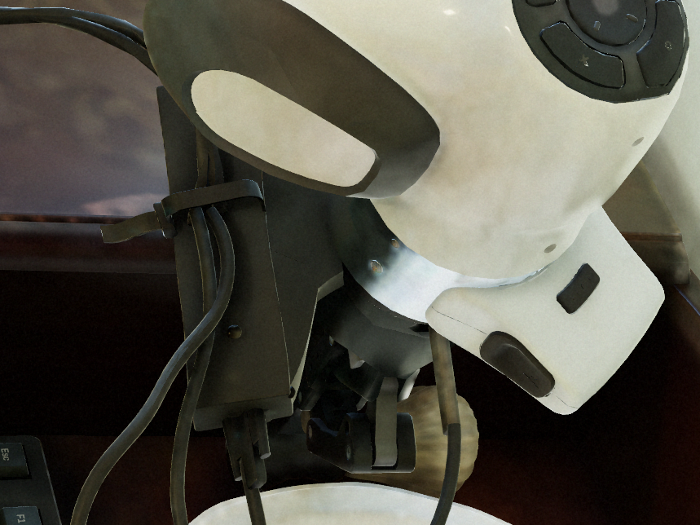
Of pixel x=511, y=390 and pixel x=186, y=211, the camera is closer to pixel x=186, y=211.
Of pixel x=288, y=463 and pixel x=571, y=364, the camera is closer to pixel x=571, y=364.
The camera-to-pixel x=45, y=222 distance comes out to 4.4 ft.
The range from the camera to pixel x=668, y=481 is 4.8 ft.
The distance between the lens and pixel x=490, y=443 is 4.9 ft.
